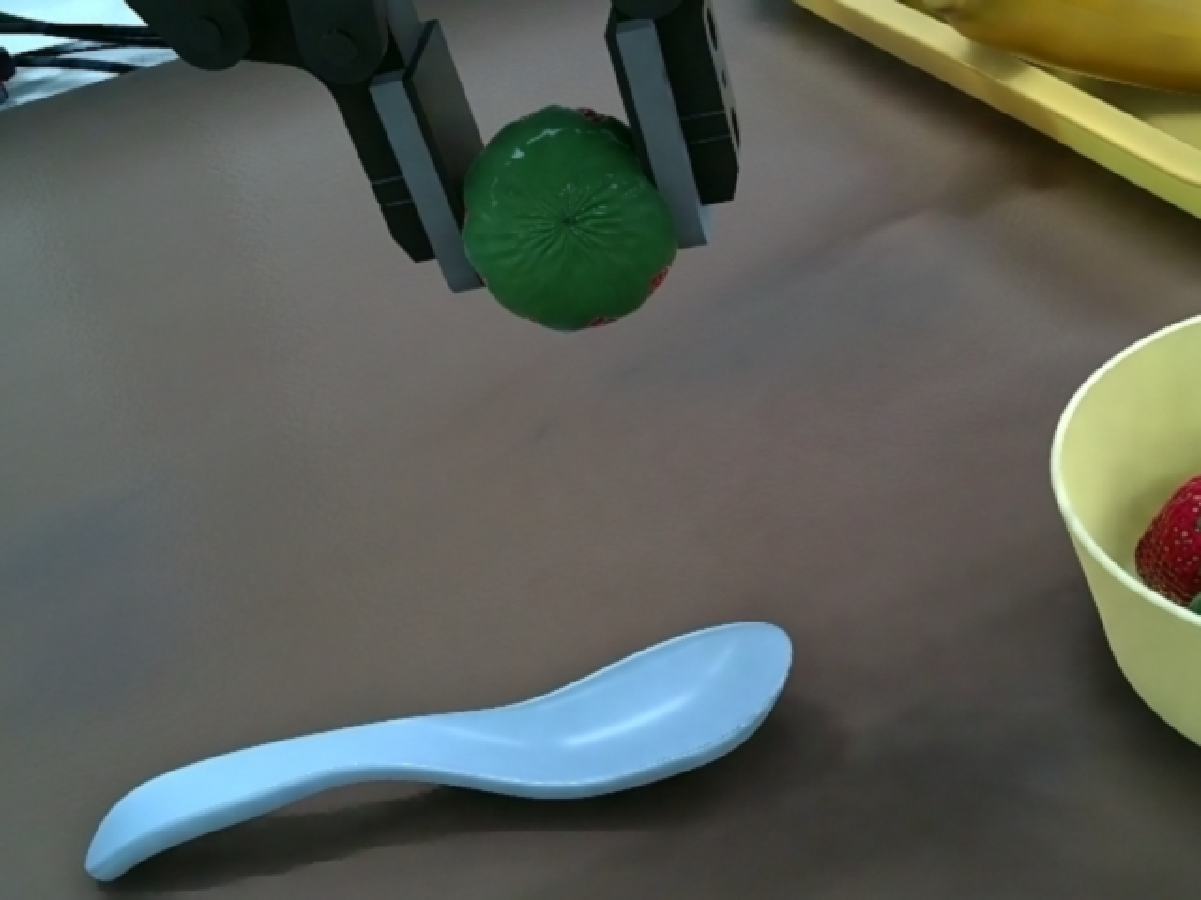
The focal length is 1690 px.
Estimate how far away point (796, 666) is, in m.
0.367
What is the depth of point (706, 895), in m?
0.319
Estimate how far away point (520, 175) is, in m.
0.247
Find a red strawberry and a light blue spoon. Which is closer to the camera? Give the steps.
Red strawberry: at (588, 237), depth ≈ 24.8 cm
Light blue spoon: at (614, 713), depth ≈ 35.4 cm
Comparison: 24.8 < 35.4
Closer: red strawberry
